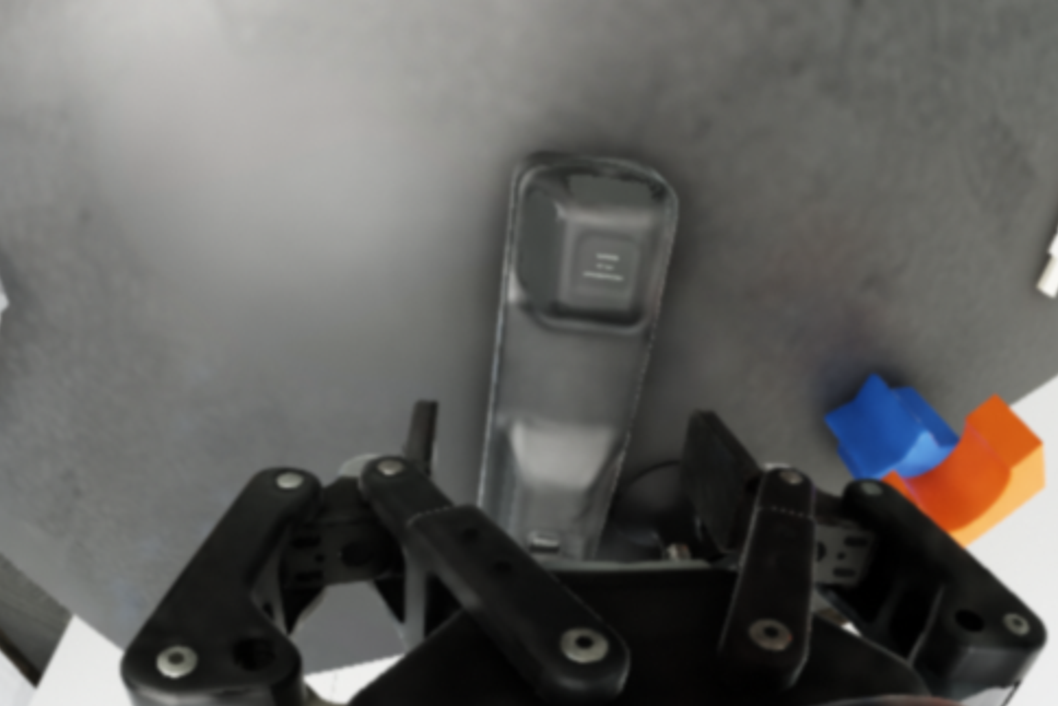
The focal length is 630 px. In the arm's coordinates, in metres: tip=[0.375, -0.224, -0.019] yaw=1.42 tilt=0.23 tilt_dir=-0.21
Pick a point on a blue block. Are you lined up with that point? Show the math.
Blue block: at (868, 444)
Going straight down, the gripper lands at: (555, 386)
Gap right in the picture: about 0.118 m
Gap up in the picture: about -0.016 m
Picture right, in the arm's axes = (cos(yaw), sin(yaw)) = (cos(1.42), sin(1.42)) = (0.150, 0.989)
Picture up, in the arm's axes = (-sin(yaw), cos(yaw)) = (-0.989, 0.150)
Move = gap right * picture right + gap up * picture up = 0.118 * (0.150, 0.989) + (-0.016) * (-0.989, 0.150) = (0.034, 0.114) m
Goal = tip + move = (0.375, -0.224) + (0.034, 0.114) = (0.409, -0.110) m
Distance to move = sqrt(0.034^2 + 0.114^2) = 0.119 m
Lined up (within 0.02 m)? 0.119 >= 0.02, so no
